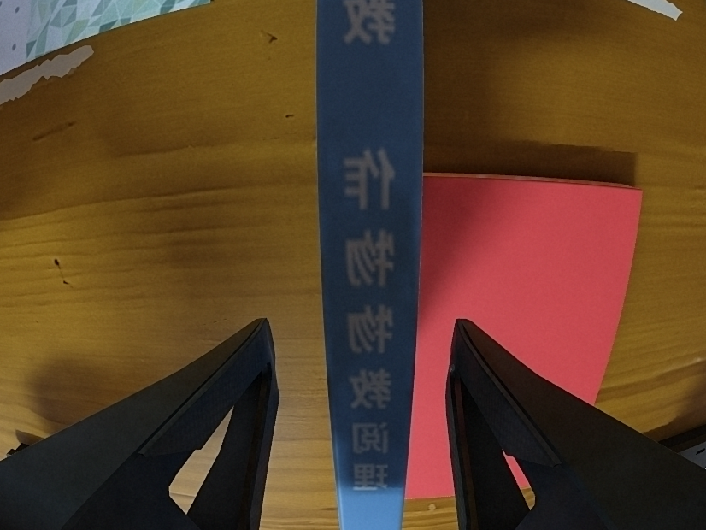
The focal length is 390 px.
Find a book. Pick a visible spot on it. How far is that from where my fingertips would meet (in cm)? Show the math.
Where the fingertips would meet: pixel (358, 341), depth ≈ 10.0 cm
Book: pixel (385, 320), depth ≈ 6.3 cm
Ahead = object depth - fingertip depth = 6.3 - 10.0 = -3.7 cm
Right of the fingertips ≈ 0.5 cm
Down from the fingertips ≈ -1.1 cm
Distance = sqrt(ahead^2 + right^2 + down^2) = sqrt((-3.7)^2 + 0.5^2 + (-1.1)^2) = 3.9 cm
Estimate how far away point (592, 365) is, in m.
0.228
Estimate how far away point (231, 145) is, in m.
0.207
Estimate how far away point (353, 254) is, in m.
0.059
